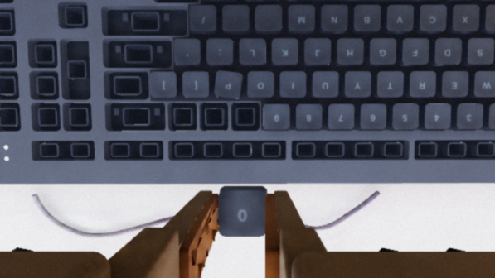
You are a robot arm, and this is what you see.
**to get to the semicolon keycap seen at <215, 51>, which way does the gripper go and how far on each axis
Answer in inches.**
It's 0.9 inches left, 2.6 inches up and 3.0 inches forward.

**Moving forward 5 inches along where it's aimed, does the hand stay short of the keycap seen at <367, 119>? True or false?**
False.

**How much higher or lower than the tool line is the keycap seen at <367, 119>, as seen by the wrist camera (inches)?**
Approximately 1.0 inches up.

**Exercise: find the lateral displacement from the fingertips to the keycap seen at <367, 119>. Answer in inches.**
2.7 inches right.

